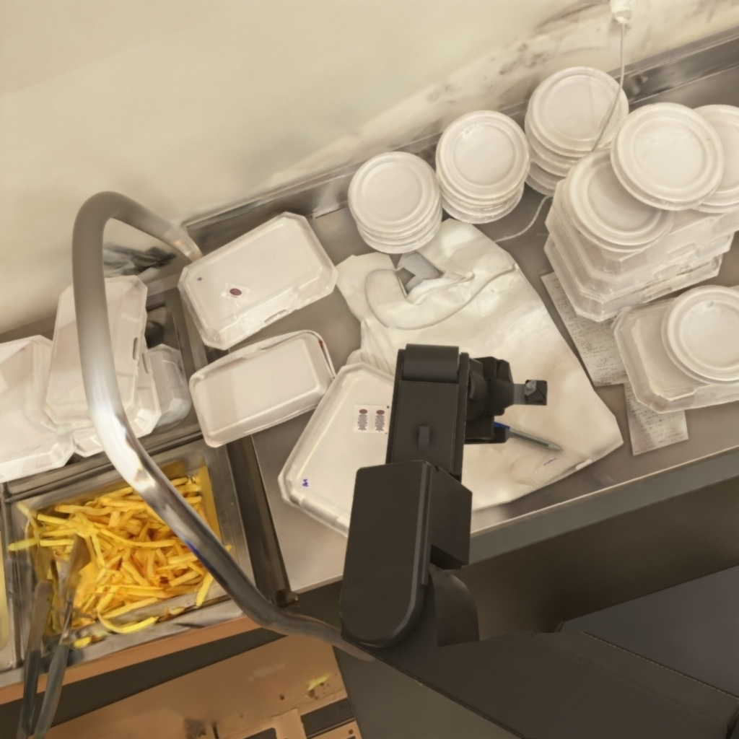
Euclidean the white foam container @ column 284, row 379–the white bowl @ column 493, row 170:
43.0 cm
the white bowl @ column 493, row 170 z-depth:
111.0 cm
the foam box @ column 283, row 265 depth:
116.0 cm
point column 270, row 703 z distance from camera:
179.1 cm
point column 434, row 322 depth estimate:
113.6 cm
